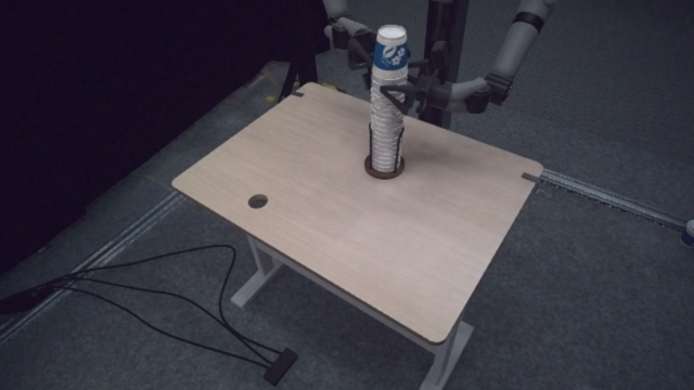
Seen from the camera, the surface at (545, 304) lies at a depth of 1.5 m.
As far as I can tell, the black wire cup holder near (396, 170) is 1.1 m from the camera.
The surface at (4, 93) is at a depth of 1.5 m.
